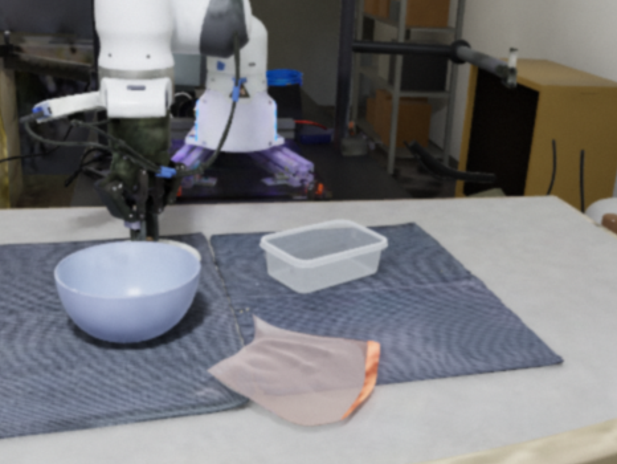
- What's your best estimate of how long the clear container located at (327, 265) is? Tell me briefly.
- The maximum extent of the clear container located at (327, 265) is roughly 15.8 centimetres.
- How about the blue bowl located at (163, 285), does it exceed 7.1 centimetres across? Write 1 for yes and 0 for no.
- 1
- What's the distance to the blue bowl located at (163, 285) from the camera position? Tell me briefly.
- From the viewpoint of this photo, the blue bowl located at (163, 285) is 88.1 centimetres away.
